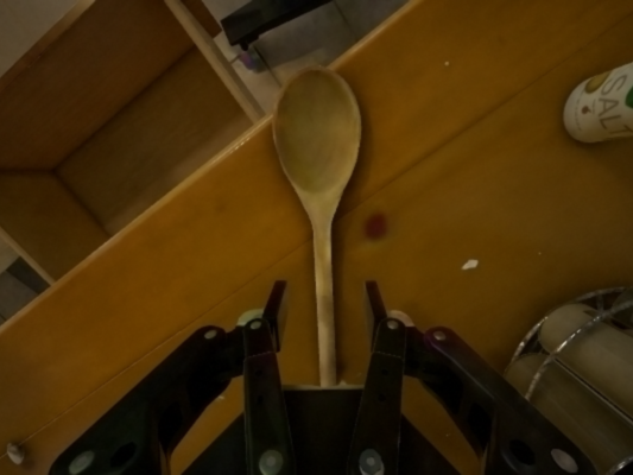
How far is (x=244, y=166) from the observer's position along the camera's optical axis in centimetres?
18.5

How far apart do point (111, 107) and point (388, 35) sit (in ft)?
1.401

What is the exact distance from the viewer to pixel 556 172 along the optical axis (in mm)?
176

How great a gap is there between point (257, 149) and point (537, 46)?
0.191 metres

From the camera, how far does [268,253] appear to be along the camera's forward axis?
0.199 meters

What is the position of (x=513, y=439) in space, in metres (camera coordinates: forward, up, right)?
(0.068, -0.054, 0.053)

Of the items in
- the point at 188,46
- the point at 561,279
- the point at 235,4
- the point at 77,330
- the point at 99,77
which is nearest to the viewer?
the point at 561,279

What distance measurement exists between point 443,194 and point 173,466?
1.083 feet

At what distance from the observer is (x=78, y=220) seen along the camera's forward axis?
1.430 feet

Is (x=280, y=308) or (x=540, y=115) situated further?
(x=540, y=115)

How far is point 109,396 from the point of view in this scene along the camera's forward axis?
0.233m

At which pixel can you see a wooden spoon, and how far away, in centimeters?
(318, 94), 16.4 centimeters

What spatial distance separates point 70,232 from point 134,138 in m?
0.169

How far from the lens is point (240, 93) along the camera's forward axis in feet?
0.961

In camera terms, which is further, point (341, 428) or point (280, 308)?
point (280, 308)

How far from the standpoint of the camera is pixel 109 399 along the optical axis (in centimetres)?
23.3

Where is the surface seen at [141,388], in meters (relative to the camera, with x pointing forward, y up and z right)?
(0.090, -0.050, -0.057)

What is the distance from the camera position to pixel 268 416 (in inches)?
2.98
